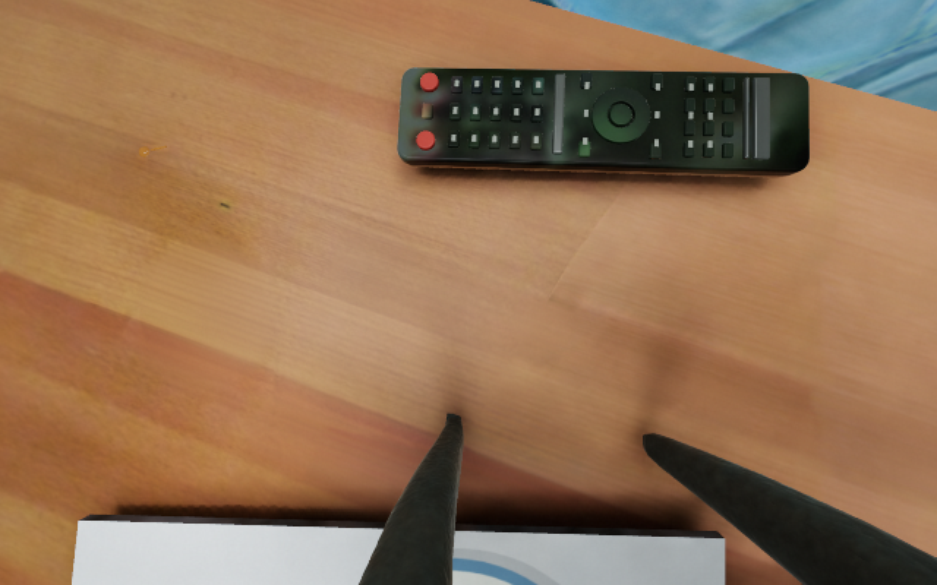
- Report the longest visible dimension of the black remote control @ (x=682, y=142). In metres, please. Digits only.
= 0.172
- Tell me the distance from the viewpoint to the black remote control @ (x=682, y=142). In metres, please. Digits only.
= 0.119
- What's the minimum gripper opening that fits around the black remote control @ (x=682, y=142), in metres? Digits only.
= 0.044
